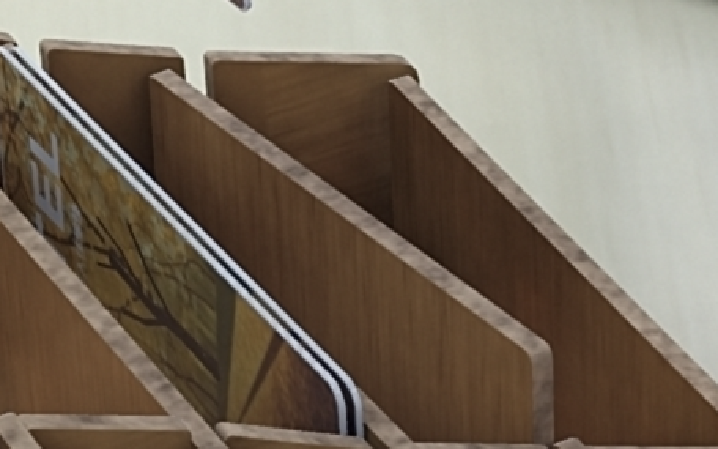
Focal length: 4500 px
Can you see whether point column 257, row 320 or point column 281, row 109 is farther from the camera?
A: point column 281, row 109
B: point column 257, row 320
A: point column 281, row 109
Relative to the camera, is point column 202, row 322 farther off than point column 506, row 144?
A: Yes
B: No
B: No
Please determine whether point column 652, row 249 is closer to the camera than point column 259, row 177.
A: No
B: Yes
A: No
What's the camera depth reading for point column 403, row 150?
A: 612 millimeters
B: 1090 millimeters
A: 612 millimeters
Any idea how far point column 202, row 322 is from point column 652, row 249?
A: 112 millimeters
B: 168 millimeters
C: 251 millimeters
B: 168 millimeters
